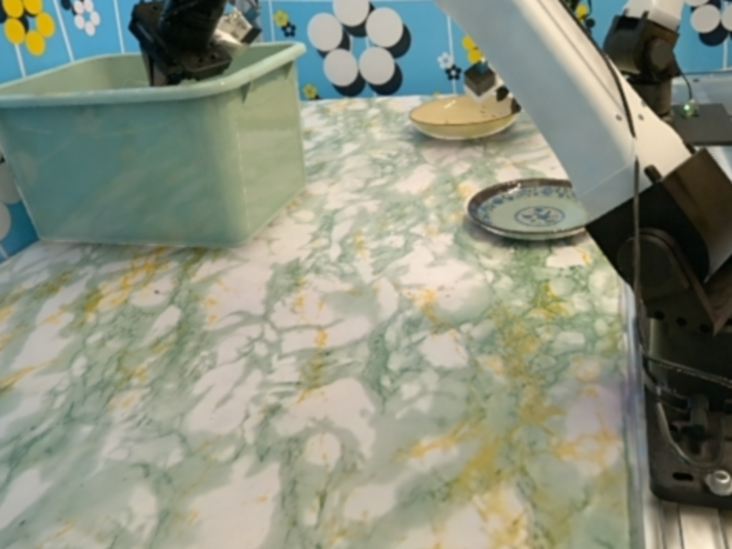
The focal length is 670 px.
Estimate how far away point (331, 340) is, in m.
0.572
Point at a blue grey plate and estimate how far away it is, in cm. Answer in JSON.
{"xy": [563, 217], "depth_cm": 72.8}
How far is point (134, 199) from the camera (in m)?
0.776
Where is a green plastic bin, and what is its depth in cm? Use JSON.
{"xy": [101, 116], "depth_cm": 73.1}
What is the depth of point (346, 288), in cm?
65.0
